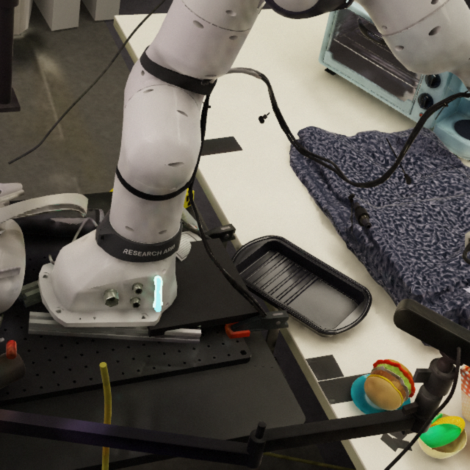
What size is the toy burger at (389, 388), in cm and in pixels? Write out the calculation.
True size ≈ 7.7 cm
Edges: (380, 407), (401, 363)
Size in the image = √((401 − 380)² + (407 − 363)²) = 49 px
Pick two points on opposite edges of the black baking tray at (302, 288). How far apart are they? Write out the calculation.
True size ≈ 25.9 cm
Edges: (239, 248), (360, 322)
Size in the image = √((360 − 239)² + (322 − 248)²) = 142 px
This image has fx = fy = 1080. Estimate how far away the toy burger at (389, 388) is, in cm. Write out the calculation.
Distance from the camera = focal length × true size ÷ size in the image = 1080 × 7.7 ÷ 49 = 169.7 cm
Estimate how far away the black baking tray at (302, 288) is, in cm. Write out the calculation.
Distance from the camera = focal length × true size ÷ size in the image = 1080 × 25.9 ÷ 142 = 197.0 cm
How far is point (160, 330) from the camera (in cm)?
169.5
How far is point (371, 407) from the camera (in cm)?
172.4
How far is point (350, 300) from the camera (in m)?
1.915
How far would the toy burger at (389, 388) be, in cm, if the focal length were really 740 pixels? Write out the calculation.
Distance from the camera = focal length × true size ÷ size in the image = 740 × 7.7 ÷ 49 = 116.3 cm
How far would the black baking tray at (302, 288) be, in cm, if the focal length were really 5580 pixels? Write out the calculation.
Distance from the camera = focal length × true size ÷ size in the image = 5580 × 25.9 ÷ 142 = 1017.8 cm
